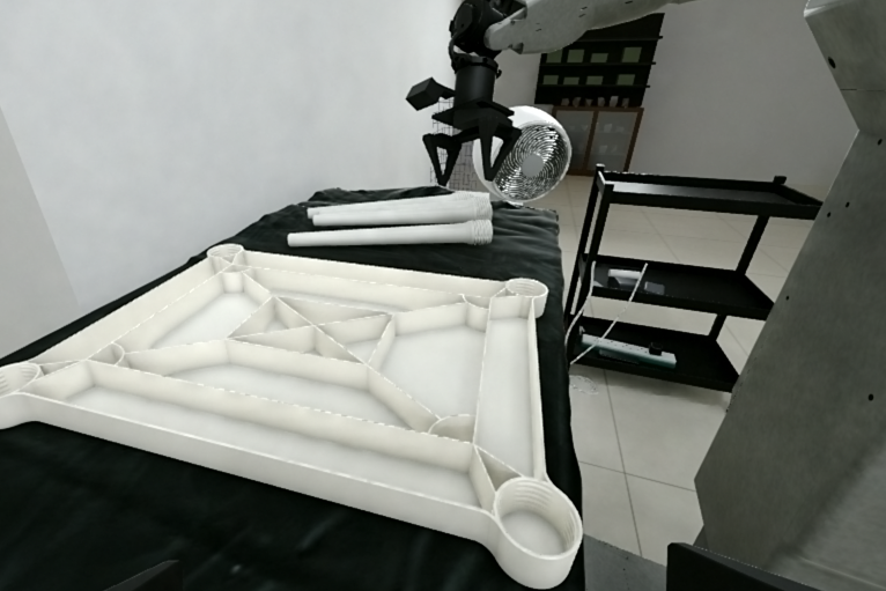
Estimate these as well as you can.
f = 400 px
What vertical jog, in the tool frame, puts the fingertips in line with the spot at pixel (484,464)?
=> Down by 11.1cm
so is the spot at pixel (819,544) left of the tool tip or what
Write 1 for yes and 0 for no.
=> 0
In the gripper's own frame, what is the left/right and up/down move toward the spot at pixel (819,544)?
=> Right by 27.8cm / down by 12.9cm
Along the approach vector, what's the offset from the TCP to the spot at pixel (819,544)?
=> Roughly 19.0cm
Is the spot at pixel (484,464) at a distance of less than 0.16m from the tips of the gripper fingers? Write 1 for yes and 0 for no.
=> 0
